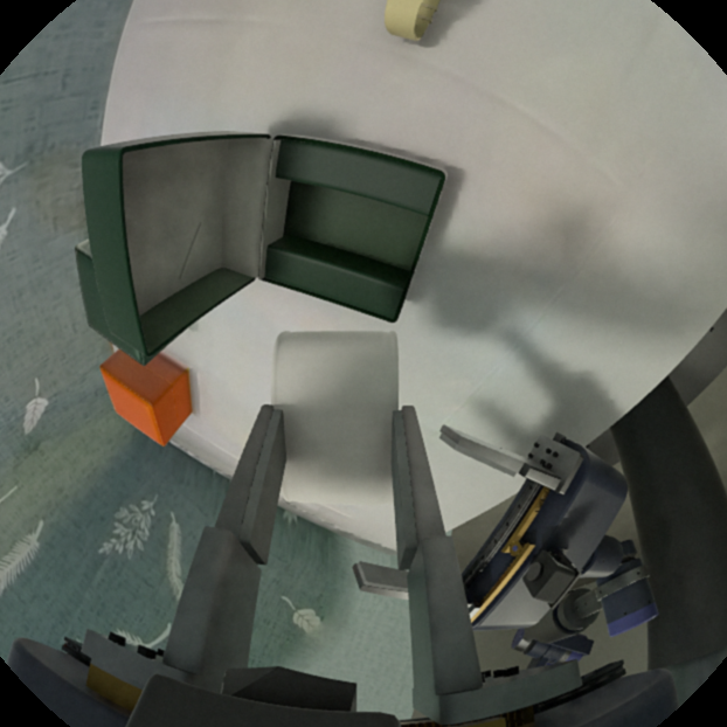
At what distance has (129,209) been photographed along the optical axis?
0.388 feet

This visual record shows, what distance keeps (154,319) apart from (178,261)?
0.041 metres

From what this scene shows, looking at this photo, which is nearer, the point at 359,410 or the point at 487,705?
the point at 487,705

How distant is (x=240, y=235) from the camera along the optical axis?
0.196m

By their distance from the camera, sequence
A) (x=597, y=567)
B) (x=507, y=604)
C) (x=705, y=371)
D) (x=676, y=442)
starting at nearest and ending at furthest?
1. (x=507, y=604)
2. (x=597, y=567)
3. (x=676, y=442)
4. (x=705, y=371)

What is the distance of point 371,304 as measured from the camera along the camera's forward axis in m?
0.207

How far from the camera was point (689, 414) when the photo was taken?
1.047ft

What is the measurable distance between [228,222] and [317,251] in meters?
0.067

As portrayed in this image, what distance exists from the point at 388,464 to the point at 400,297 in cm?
12.0

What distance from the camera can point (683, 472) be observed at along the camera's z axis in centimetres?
25.7

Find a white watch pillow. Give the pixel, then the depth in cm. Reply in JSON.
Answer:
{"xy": [361, 378], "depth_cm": 10.4}

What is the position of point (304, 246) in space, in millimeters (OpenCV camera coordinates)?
(-41, -82, 210)

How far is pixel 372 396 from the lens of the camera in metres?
0.104

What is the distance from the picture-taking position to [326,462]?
10.7 centimetres

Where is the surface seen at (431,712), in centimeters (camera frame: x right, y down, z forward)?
(1.2, 6.3, 3.2)

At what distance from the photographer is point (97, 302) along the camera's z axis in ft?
0.756

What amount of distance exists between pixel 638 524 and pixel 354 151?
21.72 inches

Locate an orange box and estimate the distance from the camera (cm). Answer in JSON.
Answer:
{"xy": [165, 392], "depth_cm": 33.1}

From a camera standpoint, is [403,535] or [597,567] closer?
[403,535]

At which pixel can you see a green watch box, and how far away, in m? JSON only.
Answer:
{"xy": [185, 240], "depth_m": 0.169}
